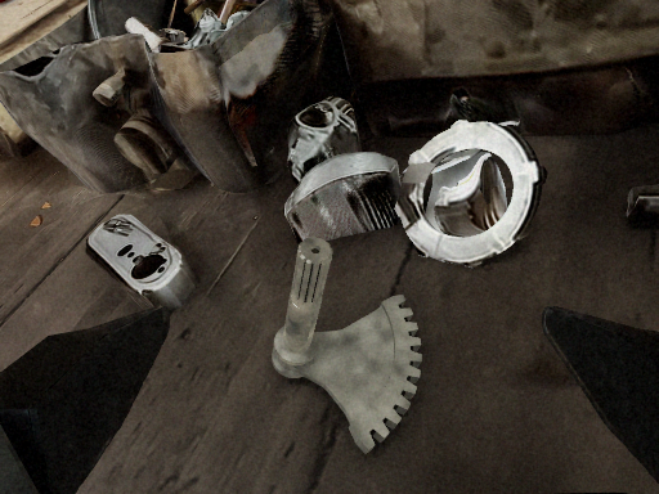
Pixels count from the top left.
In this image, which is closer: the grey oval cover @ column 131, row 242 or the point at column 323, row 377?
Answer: the point at column 323, row 377
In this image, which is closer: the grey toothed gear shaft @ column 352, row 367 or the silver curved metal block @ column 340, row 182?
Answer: the grey toothed gear shaft
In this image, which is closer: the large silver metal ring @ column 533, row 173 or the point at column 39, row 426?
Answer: the point at column 39, row 426
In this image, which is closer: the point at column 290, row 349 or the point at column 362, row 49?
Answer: the point at column 290, row 349
